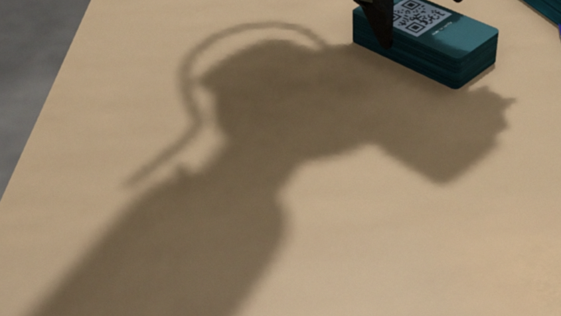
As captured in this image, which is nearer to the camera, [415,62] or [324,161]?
[324,161]

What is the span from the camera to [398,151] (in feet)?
1.655

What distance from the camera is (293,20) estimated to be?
613 mm

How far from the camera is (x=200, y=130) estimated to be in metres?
0.529

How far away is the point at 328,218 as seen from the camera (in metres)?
0.468

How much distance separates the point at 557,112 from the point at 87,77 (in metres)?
0.282

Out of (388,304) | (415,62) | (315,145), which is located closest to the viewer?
(388,304)

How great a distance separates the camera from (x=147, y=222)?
0.473 m

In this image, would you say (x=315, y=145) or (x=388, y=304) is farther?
(x=315, y=145)

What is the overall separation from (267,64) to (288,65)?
0.042ft

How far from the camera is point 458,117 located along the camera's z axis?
524 millimetres

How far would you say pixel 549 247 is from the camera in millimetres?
444

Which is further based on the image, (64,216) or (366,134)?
(366,134)

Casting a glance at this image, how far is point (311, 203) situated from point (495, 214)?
92mm

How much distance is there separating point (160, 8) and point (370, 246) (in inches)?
10.49

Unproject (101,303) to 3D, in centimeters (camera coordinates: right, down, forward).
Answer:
(-8.4, 6.8, 43.2)

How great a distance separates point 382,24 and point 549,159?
0.393 ft

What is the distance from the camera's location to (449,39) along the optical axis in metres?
0.545

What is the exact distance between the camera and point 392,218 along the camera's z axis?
1.526 ft

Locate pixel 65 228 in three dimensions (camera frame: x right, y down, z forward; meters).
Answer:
(-0.111, 0.036, 0.473)

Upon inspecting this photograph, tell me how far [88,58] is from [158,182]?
0.138 meters

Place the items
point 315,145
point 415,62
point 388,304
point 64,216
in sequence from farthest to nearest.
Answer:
point 415,62
point 315,145
point 64,216
point 388,304

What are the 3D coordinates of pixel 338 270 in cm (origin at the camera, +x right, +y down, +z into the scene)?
(2.7, 5.3, 44.0)
